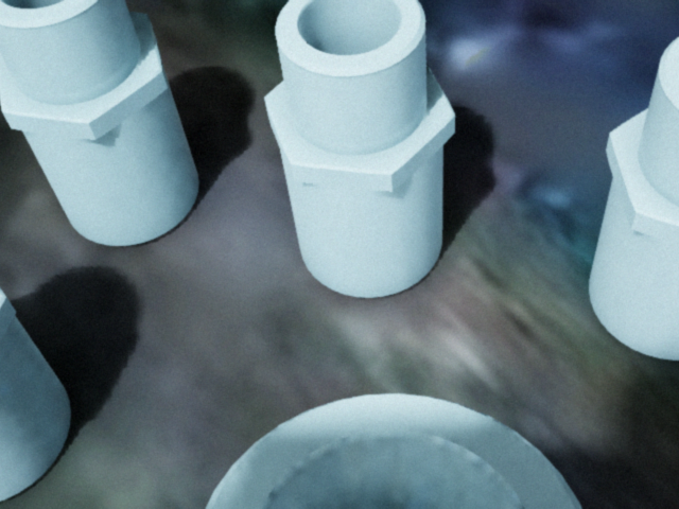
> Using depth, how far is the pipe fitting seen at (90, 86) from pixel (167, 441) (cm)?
6.9cm
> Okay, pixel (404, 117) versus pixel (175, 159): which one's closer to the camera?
Pixel (404, 117)
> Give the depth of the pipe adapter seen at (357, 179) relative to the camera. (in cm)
16.3cm
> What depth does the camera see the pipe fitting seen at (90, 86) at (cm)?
17.5cm
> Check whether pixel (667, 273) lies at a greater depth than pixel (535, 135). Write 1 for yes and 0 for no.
0
